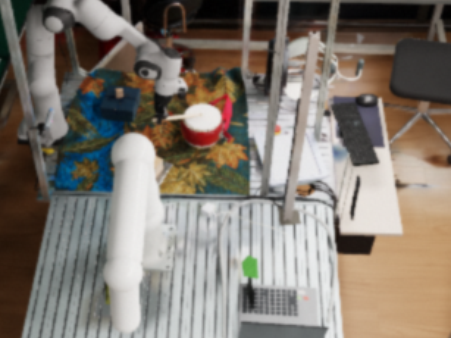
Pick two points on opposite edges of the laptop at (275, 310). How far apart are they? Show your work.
Real size ~ 26.0 cm
Edge pixels: (239, 308), (316, 313)
Size in the image = sqrt((316 - 239)**2 + (313 - 308)**2) = 77 px
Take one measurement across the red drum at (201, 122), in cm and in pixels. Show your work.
Real size ~ 19.2 cm
Edge pixels: (194, 104), (210, 146)
Size in the image = sqrt((210 - 194)**2 + (146 - 104)**2) = 45 px
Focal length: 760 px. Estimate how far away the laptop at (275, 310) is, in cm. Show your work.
Depth = focal length * real size / size in the image = 760 * 26.0 / 77 = 256.6 cm
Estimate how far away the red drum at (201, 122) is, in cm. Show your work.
Depth = focal length * real size / size in the image = 760 * 19.2 / 45 = 324.3 cm
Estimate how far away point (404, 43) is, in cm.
398.0
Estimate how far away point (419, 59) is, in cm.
389.3
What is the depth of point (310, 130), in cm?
318.7
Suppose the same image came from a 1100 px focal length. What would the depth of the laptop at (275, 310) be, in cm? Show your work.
Depth = focal length * real size / size in the image = 1100 * 26.0 / 77 = 371.4 cm
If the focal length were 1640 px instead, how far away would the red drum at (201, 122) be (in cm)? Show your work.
Depth = focal length * real size / size in the image = 1640 * 19.2 / 45 = 699.7 cm
